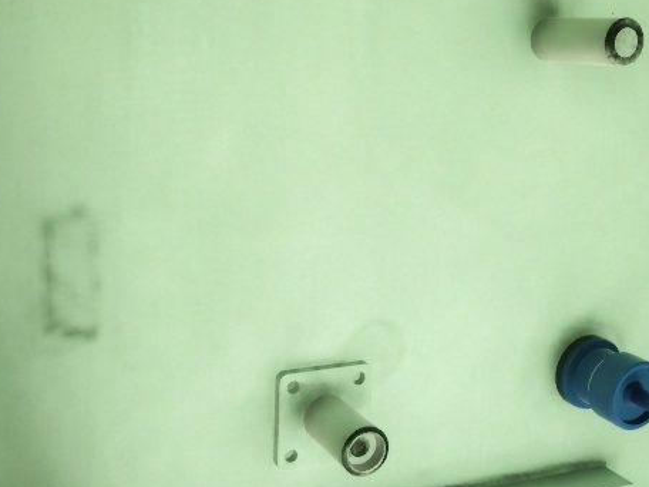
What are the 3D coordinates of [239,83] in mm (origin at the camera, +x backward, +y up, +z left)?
(-146, 25, 13)

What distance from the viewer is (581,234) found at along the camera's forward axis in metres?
0.183

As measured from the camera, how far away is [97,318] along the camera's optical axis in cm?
14.5

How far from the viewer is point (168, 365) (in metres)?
0.151

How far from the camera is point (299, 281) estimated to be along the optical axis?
15.9cm

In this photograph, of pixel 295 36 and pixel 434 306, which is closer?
pixel 295 36

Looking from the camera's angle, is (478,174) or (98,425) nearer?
(98,425)

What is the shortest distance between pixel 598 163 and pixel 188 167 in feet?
0.262

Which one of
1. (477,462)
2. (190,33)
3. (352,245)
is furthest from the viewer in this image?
(477,462)

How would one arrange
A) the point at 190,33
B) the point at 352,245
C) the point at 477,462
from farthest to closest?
the point at 477,462, the point at 352,245, the point at 190,33

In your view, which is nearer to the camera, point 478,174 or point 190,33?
point 190,33

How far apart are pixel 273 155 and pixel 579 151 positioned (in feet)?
0.200

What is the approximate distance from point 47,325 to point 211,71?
45mm

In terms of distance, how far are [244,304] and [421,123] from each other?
0.043m

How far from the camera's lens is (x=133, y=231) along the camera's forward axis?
0.144 m

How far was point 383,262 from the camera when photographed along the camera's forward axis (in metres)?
0.165

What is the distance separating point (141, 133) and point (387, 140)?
0.042 m

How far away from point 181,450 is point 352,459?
1.10 inches

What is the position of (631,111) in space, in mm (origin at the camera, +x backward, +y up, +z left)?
(-181, 25, -57)

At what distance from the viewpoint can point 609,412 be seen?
6.90 inches

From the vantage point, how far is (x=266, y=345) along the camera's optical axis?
158 millimetres

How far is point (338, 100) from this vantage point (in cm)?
15.4

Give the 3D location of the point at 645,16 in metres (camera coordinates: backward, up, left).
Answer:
(-0.178, 0.042, -0.059)
